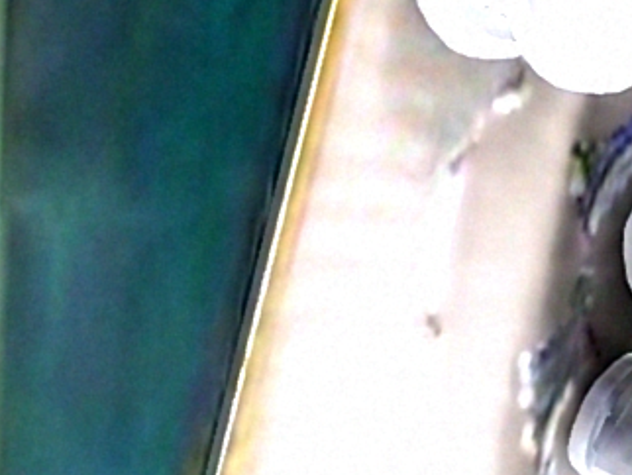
**Question:** So is the point at (44, 34) further from the camera than 9 centimetres, would you say? Write 1 for yes and 0 for no.
**Answer:** 1

**Question:** Along the viewing direction, how far away is the point at (532, 218)?
**Answer:** Around 17.7 centimetres

**Question:** Does the camera see the point at (481, 419) from a shorter distance than the point at (85, 442)? Write 1 for yes and 0 for no.
**Answer:** 0

**Question:** For this image, is the point at (154, 16) less than 18 centimetres away from the camera? Write 1 for yes and 0 for no.
**Answer:** 1

**Question:** camera to the point at (625, 407) distance pls
**Answer:** Around 19.4 centimetres

**Question:** i need the depth for the point at (99, 371)
**Answer:** Around 13.9 centimetres

**Question:** Not the pixel distance, the real one: how far is the point at (85, 442) from the point at (625, 407)?
**Answer:** Around 10.1 centimetres

